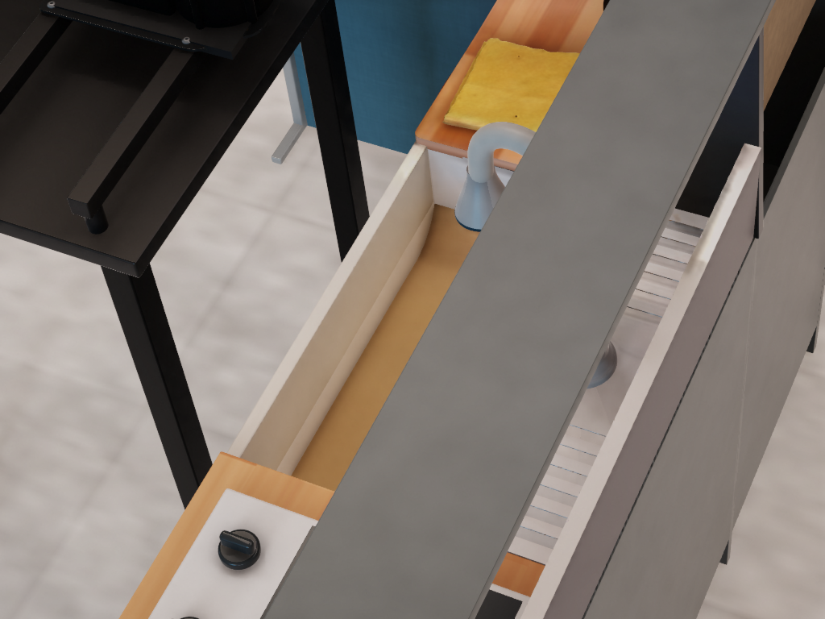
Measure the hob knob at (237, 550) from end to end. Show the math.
Physical size ≈ 3.1 cm
Endpoints: (217, 550), (260, 550)
Apparent size = 260 - 217 = 43 px
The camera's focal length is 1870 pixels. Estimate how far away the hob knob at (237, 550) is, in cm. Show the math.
Distance from the camera = focal length × physical size / apparent size = 1870 × 3.1 / 43 = 134.8 cm
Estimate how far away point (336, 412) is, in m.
1.552
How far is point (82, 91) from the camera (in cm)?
169.4
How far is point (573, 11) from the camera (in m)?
1.663
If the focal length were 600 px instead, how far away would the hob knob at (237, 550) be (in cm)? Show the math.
Distance from the camera = focal length × physical size / apparent size = 600 × 3.1 / 43 = 43.3 cm
